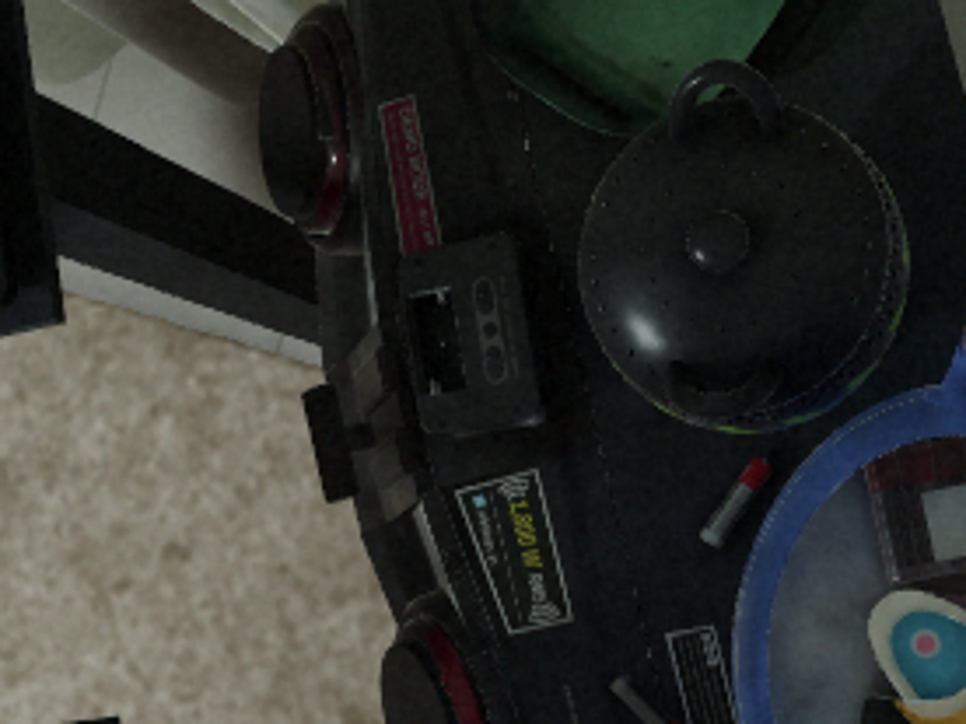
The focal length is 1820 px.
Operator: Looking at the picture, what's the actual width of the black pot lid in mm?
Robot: Looks like 117mm.
